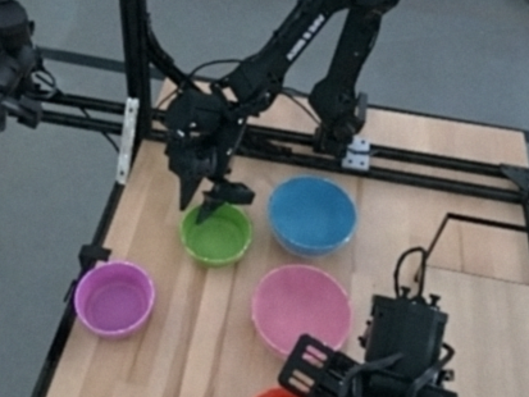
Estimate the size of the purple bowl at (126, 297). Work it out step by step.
Actual span: about 11.7 cm
Edge pixels: (75, 300), (152, 300)
Span in pixels = 152 - 75 = 77 px
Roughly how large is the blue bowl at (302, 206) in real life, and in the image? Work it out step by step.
Actual span: about 14.9 cm
Edge pixels: (279, 184), (340, 245)
Span in pixels = sqrt((340 - 279)^2 + (245 - 184)^2) = 86 px
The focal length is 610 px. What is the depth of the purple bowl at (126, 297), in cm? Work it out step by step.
Depth = focal length * actual span / span in pixels = 610 * 11.7 / 77 = 92.7 cm
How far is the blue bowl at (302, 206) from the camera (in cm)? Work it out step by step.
Depth = focal length * actual span / span in pixels = 610 * 14.9 / 86 = 105.7 cm
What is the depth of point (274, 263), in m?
1.027
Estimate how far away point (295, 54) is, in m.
0.911
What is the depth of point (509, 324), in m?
0.918
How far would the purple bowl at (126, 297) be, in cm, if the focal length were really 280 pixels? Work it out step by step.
Depth = focal length * actual span / span in pixels = 280 * 11.7 / 77 = 42.5 cm
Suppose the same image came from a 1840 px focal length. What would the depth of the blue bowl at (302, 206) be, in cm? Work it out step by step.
Depth = focal length * actual span / span in pixels = 1840 * 14.9 / 86 = 318.8 cm
